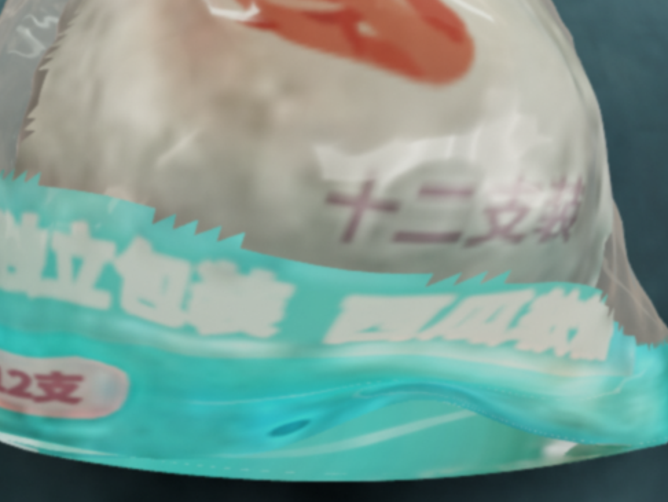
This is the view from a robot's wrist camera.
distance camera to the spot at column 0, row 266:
69 mm.
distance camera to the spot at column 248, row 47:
61 mm.
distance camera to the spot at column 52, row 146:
68 mm.
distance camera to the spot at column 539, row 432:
70 mm.
